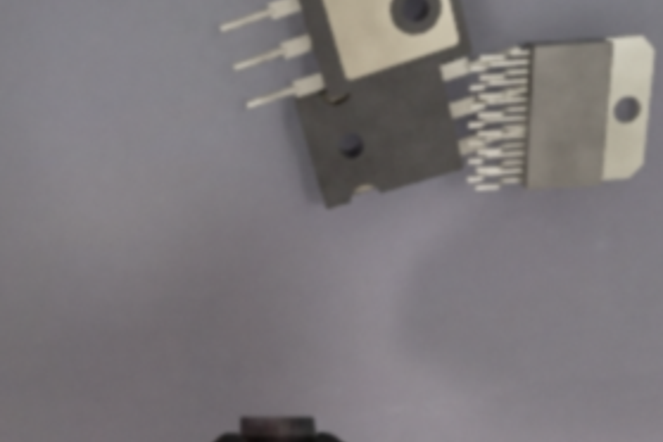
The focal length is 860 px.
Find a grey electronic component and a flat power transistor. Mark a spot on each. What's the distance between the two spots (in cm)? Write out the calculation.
Grey electronic component: at (602, 67), depth ≈ 11.5 cm
Flat power transistor: at (350, 53), depth ≈ 11.5 cm
Offset in the image plane ≈ 3.4 cm
Depth offset = 11.5 - 11.5 = 0.0 cm
Straight-line distance = sqrt(offset in the image plane^2 + depth offset^2) = sqrt(3.4^2 + 0.0^2) = 3.4 cm
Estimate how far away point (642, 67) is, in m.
0.119
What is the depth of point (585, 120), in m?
0.118
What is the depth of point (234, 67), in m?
0.117
